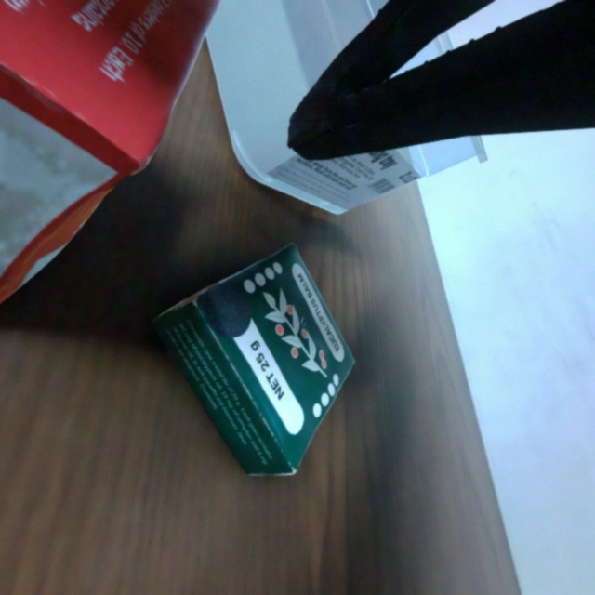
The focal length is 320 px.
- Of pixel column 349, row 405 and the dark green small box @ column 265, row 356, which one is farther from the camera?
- pixel column 349, row 405
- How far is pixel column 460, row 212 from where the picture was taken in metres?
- ~0.512 m
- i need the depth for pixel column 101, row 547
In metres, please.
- ~0.075 m
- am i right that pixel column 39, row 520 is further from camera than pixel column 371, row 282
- nope
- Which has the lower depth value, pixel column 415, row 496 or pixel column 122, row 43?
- pixel column 122, row 43
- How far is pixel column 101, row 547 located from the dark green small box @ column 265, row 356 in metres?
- ~0.060 m
